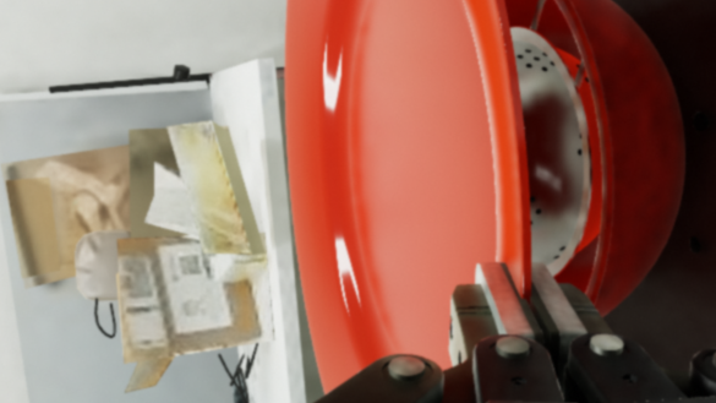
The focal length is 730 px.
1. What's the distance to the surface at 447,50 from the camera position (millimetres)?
221 millimetres
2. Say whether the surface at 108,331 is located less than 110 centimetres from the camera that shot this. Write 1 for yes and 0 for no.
0
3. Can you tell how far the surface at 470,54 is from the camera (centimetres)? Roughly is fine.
21 centimetres
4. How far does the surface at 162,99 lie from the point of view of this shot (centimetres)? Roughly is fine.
184 centimetres
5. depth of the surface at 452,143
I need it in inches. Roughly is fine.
9 inches
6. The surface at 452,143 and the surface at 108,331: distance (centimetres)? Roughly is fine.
182 centimetres
